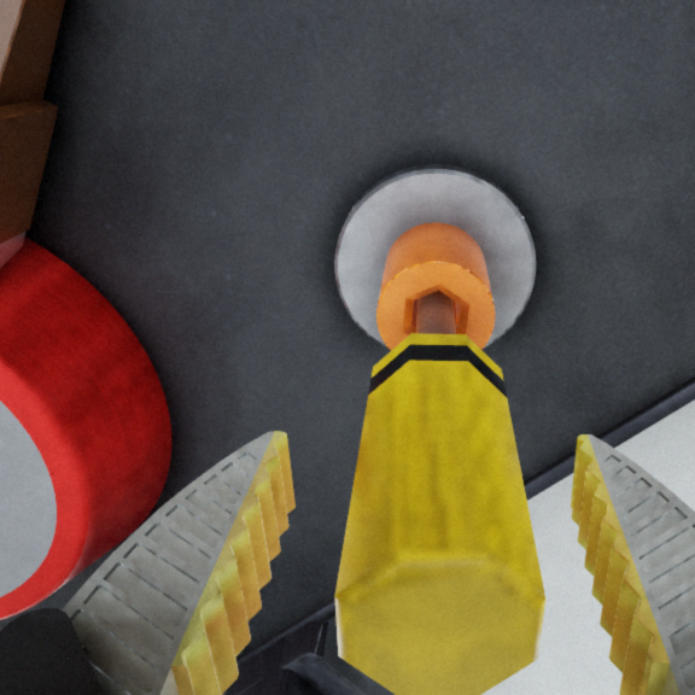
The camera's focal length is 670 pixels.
The forward offset of the holder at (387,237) from the gripper's fingertips along the approach axis is 3 inches.
Pixel (123,83) lies roughly 5 inches from the fingertips.
In the eye-in-hand camera, the up/down gap between the gripper's aim and pixel (103,39) is 2 inches up.
In the gripper's forward direction, the gap from the tips to pixel (103,39) measures 4 inches.
For the fingers to point right at the holder, the wrist-cam view says move up.
The holder is positioned to the gripper's left.
Along the gripper's pointing direction, pixel (13,286) lies ahead of the fingertips by 3 inches.
